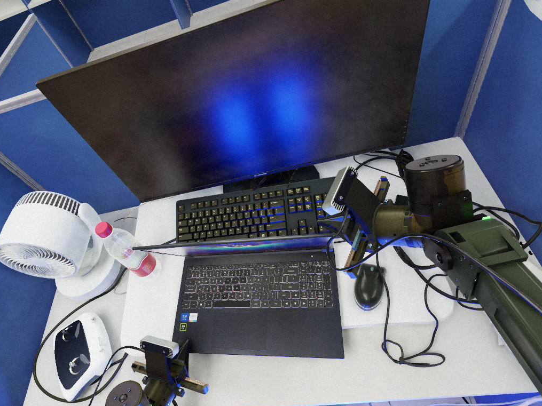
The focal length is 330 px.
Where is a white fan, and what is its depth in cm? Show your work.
Location: (50, 230)
Edge pixels: (9, 215), (119, 271)
Span in pixels = √((119 - 9)² + (271 - 215)²) = 123 px
Actual span ≈ 30.4 cm
Distance = focal length · actual span / span in pixels = 330 · 30.4 / 123 = 81.6 cm
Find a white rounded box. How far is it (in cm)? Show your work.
Location: (77, 341)
Edge pixels: (75, 319), (89, 386)
Span in pixels = √((89 - 75)² + (386 - 319)²) = 68 px
Actual span ≈ 16.5 cm
Distance = focal length · actual span / span in pixels = 330 · 16.5 / 68 = 80.1 cm
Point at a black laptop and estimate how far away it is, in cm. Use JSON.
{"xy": [221, 283], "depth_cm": 77.3}
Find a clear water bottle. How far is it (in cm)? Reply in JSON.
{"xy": [122, 242], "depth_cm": 72.8}
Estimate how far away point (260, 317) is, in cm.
70.5
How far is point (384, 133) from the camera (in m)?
0.667
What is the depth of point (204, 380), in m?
0.741
